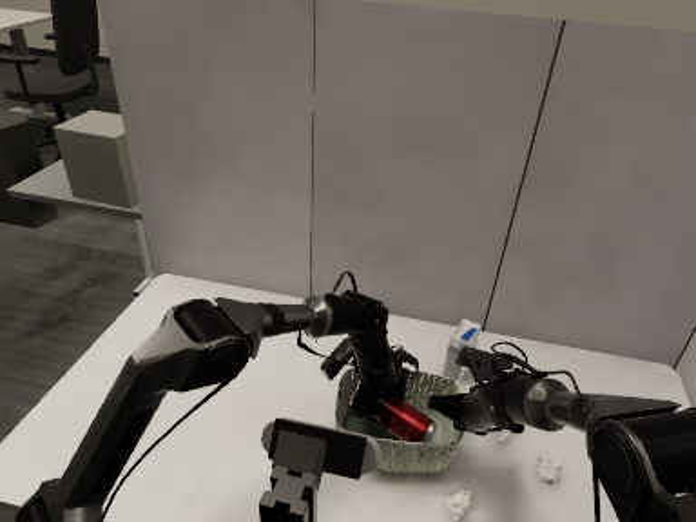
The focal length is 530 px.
Compute the norm of the vector from the point at [673, 185] to the point at [149, 437]. Use millimetres.
roughly 1013 millimeters
Work out how far the point at [461, 147] is from the camera's viewpoint. Use millimetres.
roughly 958 millimeters
Taking 2200 millimeters as the threshold, is the point at [673, 185] beyond it from the camera? Answer yes or no.
no
Find the depth of the point at [559, 178]. Use millimetres.
roughly 946 millimeters
From the camera, how far is the point at [33, 325] in millimetres?
roughly 2220 millimeters
In this picture, how far from the camera is the point at [589, 510] in millimetres?
roughly 834 millimeters
